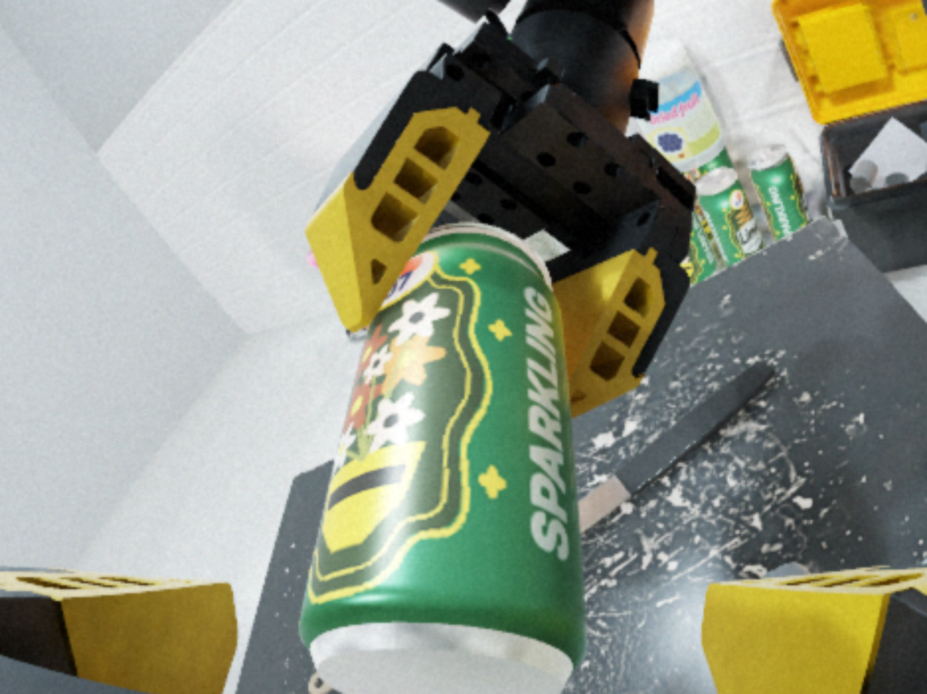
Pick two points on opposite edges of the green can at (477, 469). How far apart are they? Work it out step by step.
Real size ≈ 5.1 cm
Edges: (332, 469), (574, 469)
Size in pixels = 574 − 332 = 242 px
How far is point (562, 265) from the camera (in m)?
0.224
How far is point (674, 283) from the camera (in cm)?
19.4
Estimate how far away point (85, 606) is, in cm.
6.0
